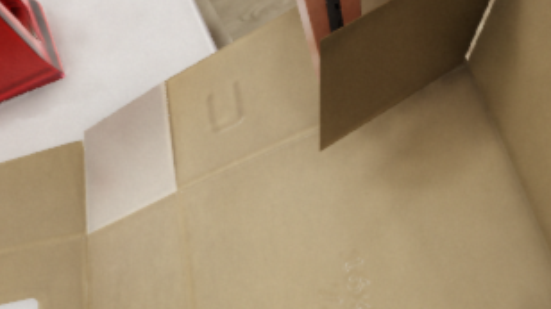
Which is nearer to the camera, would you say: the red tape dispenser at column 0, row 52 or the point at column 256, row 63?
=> The point at column 256, row 63
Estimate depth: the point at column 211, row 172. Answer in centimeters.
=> 26.8 centimetres
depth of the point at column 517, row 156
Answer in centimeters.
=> 18.7 centimetres
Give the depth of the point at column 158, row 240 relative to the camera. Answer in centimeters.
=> 27.6 centimetres
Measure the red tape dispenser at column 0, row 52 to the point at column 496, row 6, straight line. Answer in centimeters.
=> 28.7 centimetres
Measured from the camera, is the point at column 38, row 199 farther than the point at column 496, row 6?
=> Yep
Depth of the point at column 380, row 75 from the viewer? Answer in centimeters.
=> 17.6 centimetres
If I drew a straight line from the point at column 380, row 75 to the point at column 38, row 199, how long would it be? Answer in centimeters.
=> 24.2 centimetres
